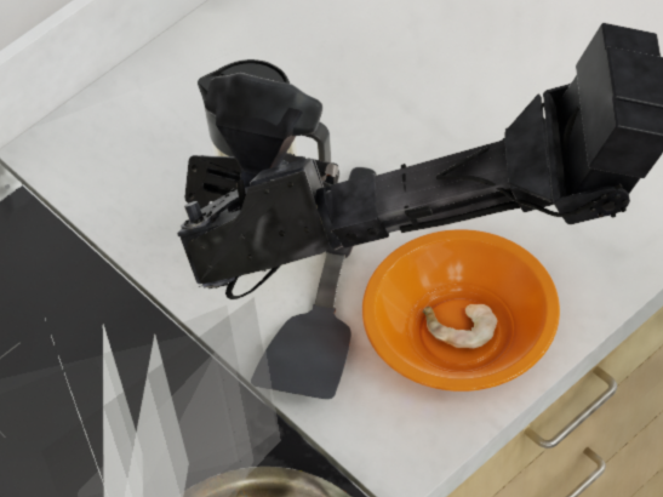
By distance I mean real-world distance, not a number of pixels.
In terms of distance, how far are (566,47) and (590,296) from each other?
304mm

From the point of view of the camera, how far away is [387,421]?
1.496 meters

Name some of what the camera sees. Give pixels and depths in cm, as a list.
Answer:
- drawer (658, 390): 182.4 cm
- orange bowl (410, 284): 155.7 cm
- black utensil (306, 349): 152.3 cm

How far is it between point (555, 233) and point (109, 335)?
425 mm

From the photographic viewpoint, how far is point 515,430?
1509 mm

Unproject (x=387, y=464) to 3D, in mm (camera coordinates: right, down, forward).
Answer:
(48, 186, 1470)

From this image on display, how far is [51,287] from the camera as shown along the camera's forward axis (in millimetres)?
1600

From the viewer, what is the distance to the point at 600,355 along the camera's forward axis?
5.083 feet

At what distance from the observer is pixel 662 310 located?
5.515 ft

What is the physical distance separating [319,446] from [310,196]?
0.338 meters

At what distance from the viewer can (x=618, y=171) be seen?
1133mm

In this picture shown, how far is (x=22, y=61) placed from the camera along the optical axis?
166.0cm

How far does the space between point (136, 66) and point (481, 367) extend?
0.513 m

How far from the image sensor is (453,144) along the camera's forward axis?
1.677m

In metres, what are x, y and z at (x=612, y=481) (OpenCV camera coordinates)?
(0.309, 0.257, 1.901)
